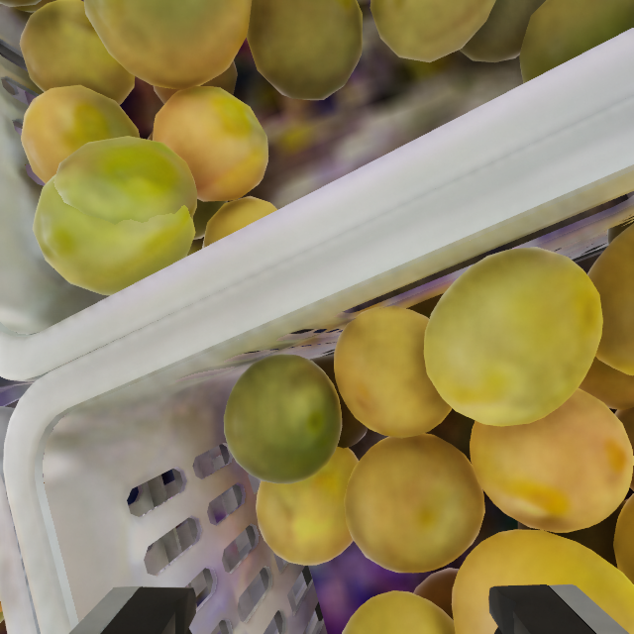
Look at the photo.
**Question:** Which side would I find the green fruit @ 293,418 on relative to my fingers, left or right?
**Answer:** left

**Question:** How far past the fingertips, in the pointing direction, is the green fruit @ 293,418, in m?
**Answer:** 0.091 meters

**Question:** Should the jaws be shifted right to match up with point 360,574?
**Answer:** yes

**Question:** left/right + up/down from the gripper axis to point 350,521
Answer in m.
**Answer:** right: 0.007 meters, then down: 0.021 meters

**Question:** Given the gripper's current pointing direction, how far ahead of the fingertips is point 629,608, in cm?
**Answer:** 4.1 centimeters

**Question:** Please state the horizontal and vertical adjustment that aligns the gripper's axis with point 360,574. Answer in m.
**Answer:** right: 0.016 meters, then down: 0.074 meters

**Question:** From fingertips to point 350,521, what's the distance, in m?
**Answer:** 0.108 meters

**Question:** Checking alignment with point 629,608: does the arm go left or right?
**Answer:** right

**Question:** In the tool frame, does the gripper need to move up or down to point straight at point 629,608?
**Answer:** down

